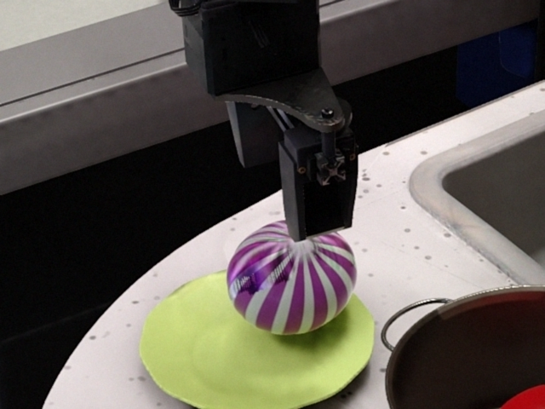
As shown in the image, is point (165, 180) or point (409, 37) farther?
point (165, 180)

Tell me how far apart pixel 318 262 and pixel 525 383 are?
9.6 centimetres

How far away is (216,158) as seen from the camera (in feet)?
4.079

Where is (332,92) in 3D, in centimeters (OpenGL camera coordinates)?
(2.2, 4.2, -81.6)

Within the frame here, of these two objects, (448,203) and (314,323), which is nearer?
(314,323)

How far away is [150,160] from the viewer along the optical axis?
1.243 m

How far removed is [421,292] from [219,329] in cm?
8.9

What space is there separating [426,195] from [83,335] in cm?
22.8

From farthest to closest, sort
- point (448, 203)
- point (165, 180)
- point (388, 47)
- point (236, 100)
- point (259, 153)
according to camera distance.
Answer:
point (165, 180) → point (388, 47) → point (448, 203) → point (259, 153) → point (236, 100)

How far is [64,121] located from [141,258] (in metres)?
0.158

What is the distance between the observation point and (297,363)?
901 mm

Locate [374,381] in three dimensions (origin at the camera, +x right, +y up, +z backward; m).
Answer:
(0.041, -0.072, -0.894)

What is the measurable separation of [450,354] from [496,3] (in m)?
0.332

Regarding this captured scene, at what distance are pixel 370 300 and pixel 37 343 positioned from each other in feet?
0.797

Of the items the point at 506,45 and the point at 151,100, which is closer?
the point at 151,100

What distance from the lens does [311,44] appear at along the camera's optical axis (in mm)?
822

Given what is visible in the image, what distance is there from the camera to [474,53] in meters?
1.262

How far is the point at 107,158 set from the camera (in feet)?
3.440

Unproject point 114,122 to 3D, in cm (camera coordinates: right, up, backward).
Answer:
(-7.5, 3.9, -104.0)

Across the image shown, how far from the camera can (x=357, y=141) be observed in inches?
49.50

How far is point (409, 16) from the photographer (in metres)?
1.108

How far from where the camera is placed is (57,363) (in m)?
1.130

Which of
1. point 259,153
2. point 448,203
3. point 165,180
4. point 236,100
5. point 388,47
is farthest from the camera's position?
point 165,180
